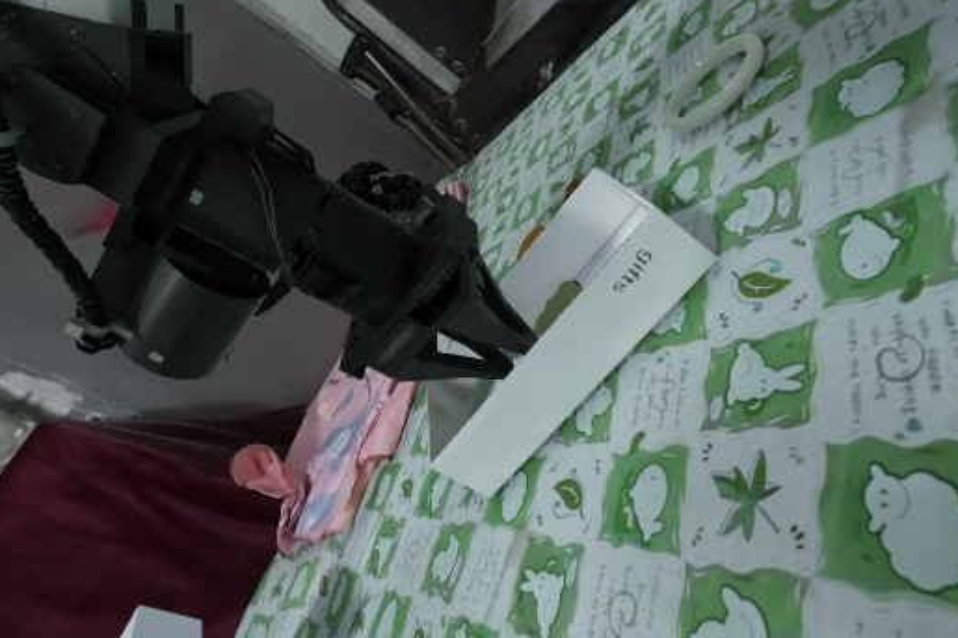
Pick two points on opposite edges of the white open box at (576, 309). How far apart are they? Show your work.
Real size ≈ 18.7 cm
Edge pixels: (442, 474), (658, 210)
Apparent size = √((658 − 442)² + (474 − 210)²) = 341 px
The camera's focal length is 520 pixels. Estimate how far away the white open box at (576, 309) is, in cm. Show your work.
Distance = focal length × real size ÷ apparent size = 520 × 18.7 ÷ 341 = 28.5 cm
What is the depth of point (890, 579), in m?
0.14
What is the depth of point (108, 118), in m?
0.20
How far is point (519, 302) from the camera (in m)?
0.37
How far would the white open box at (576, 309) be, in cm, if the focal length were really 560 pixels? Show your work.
Distance = focal length × real size ÷ apparent size = 560 × 18.7 ÷ 341 = 30.7 cm
